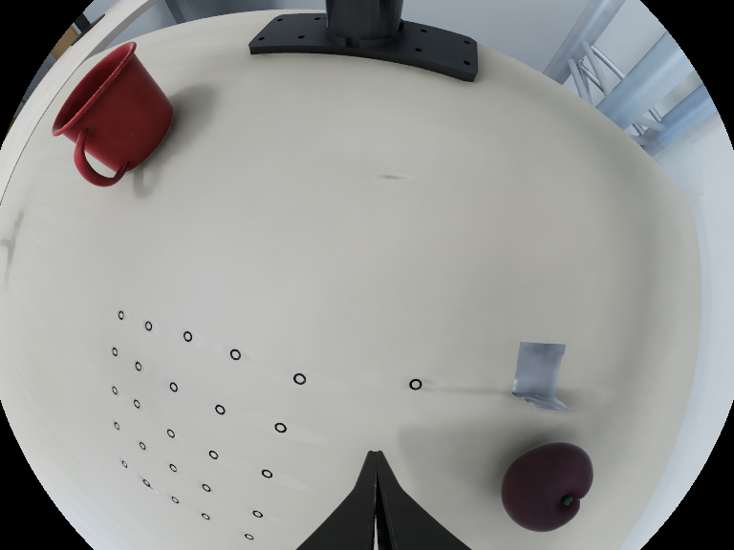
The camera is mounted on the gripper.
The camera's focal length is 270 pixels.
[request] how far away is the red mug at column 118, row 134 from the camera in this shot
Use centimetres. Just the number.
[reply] 10.8
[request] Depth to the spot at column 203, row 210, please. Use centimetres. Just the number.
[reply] 14.0
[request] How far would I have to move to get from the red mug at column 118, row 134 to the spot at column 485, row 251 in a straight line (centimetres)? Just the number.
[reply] 25.4
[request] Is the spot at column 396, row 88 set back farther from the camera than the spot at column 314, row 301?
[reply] yes
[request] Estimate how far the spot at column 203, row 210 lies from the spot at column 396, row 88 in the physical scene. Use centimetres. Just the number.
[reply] 15.6
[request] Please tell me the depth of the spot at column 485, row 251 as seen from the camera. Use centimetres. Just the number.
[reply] 14.0
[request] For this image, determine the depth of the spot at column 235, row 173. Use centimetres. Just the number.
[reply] 14.5
